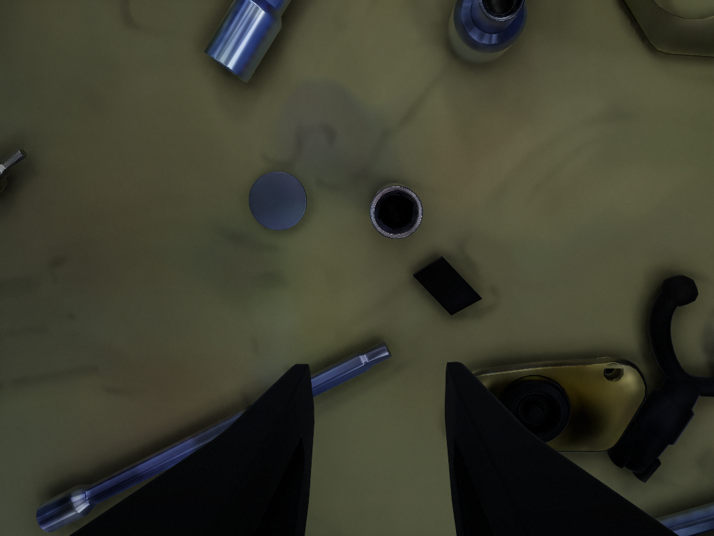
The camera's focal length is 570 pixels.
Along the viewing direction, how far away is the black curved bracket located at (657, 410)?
I'd estimate 199 mm.
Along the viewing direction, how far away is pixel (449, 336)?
I'd estimate 211 mm.
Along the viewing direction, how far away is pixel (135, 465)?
I'd estimate 217 mm.
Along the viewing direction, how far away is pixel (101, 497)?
I'd estimate 219 mm.
